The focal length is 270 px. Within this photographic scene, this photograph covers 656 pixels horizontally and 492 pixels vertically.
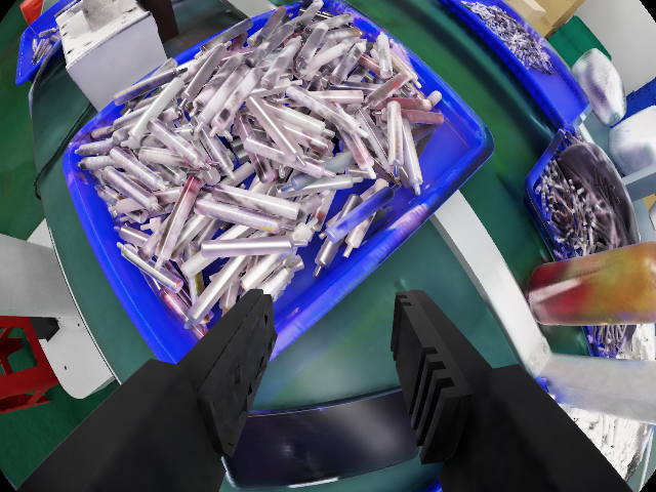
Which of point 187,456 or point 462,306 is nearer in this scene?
point 187,456

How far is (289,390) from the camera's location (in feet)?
0.62

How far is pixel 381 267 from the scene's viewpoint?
0.22 metres

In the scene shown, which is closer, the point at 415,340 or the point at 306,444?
the point at 415,340

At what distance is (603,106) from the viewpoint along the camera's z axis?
0.38 m

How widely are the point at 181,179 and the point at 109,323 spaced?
0.14 metres

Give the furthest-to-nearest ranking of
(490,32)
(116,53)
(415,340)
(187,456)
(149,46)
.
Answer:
1. (490,32)
2. (149,46)
3. (116,53)
4. (415,340)
5. (187,456)

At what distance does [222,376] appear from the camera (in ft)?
0.11

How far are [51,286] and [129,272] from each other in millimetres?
506

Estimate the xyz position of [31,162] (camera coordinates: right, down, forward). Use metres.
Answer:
(-1.637, -0.461, 0.809)

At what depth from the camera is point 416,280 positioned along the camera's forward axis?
22.3cm

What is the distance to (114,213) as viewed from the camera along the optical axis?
17.3 centimetres

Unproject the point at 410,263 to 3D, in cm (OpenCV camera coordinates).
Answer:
(7.0, 1.5, 22.4)

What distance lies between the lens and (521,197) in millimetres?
264

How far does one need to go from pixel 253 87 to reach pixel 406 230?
0.491 feet

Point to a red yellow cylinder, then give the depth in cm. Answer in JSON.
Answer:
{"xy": [613, 284], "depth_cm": 13.3}

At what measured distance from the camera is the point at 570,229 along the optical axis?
0.23m

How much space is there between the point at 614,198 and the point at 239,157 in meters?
0.46
